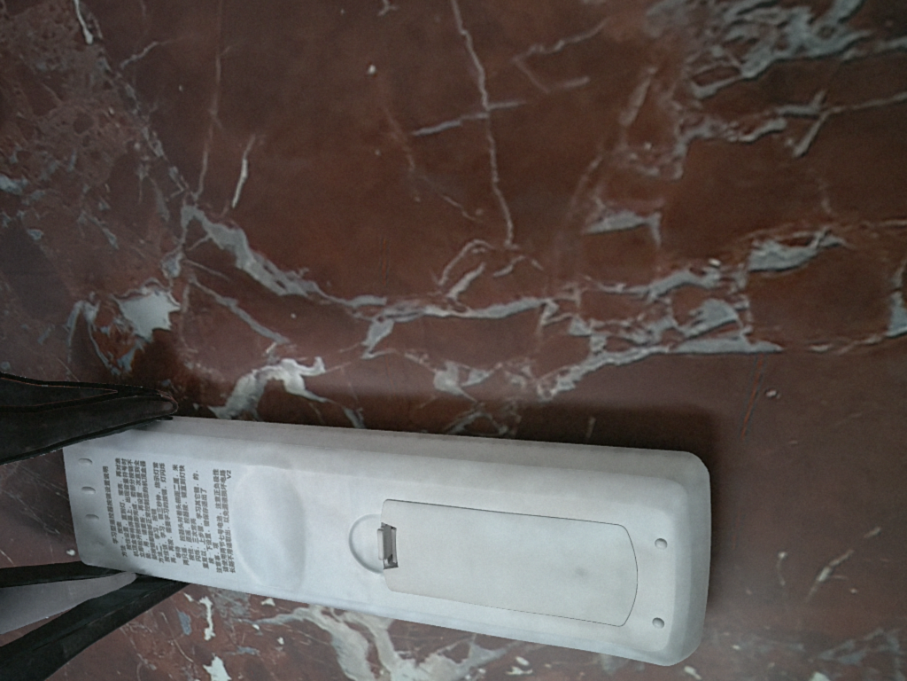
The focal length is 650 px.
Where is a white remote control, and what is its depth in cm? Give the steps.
Pixel: (131, 500)
Opposite edges: (378, 616), (391, 431)
Size in pixels = sqrt((391 - 378)^2 + (616 - 431)^2) = 185 px
Actual size ≈ 4.8 cm
Distance from the camera = focal length * actual size / size in pixels = 650 * 4.8 / 185 = 16.9 cm
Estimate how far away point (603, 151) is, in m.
0.149
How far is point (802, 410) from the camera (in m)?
0.148
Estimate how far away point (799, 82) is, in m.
0.135
